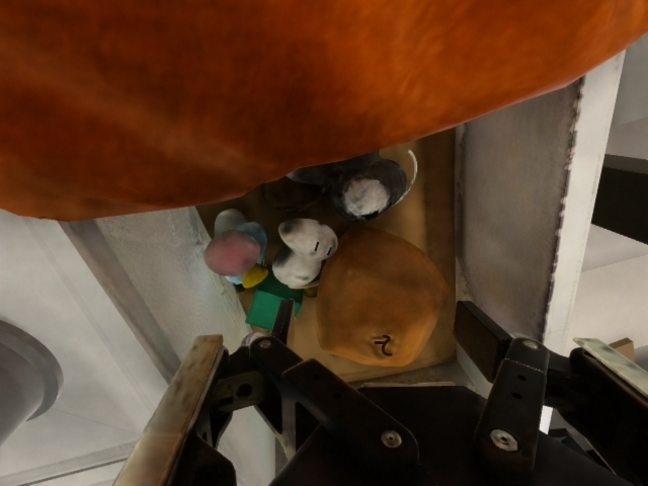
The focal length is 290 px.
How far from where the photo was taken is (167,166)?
0.236 ft

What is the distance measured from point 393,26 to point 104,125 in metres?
0.07

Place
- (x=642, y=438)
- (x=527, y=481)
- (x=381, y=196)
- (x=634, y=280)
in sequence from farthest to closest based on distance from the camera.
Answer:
(x=634, y=280), (x=381, y=196), (x=642, y=438), (x=527, y=481)

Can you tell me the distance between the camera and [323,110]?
7.8 centimetres

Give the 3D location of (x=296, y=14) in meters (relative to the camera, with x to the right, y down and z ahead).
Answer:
(-0.006, -0.051, 0.065)

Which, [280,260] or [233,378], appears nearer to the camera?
[233,378]

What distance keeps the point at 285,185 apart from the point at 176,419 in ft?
0.34

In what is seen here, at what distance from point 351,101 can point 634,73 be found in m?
0.91

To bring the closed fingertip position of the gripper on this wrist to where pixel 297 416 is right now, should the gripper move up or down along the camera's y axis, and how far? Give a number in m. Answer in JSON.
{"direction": "down", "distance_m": 0.017}

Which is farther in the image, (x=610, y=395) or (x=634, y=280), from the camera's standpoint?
(x=634, y=280)

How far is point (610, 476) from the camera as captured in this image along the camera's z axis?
66mm

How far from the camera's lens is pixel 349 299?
5.51 inches

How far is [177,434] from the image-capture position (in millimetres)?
68

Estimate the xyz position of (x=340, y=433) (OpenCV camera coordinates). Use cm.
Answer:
(0.4, 4.6, 7.1)

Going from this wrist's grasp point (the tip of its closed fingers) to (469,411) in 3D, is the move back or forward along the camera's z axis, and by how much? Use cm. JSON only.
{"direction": "back", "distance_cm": 8.6}

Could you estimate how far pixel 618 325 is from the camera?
3.146 ft

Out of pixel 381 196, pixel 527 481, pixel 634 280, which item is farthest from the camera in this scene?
pixel 634 280

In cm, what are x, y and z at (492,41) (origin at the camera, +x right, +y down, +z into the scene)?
(3.7, -4.5, 6.5)

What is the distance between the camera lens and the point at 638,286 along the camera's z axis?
0.89 meters

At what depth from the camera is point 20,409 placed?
8.5cm

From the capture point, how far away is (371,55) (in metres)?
0.07

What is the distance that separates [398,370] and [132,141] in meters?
0.24

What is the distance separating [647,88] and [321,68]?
3.131 ft

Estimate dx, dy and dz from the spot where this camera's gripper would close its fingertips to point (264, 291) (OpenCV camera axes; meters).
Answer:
(-0.063, -0.005, 0.009)

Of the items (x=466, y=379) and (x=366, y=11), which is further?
(x=466, y=379)

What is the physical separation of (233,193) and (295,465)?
0.07m

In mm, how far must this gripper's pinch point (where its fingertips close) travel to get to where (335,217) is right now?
56
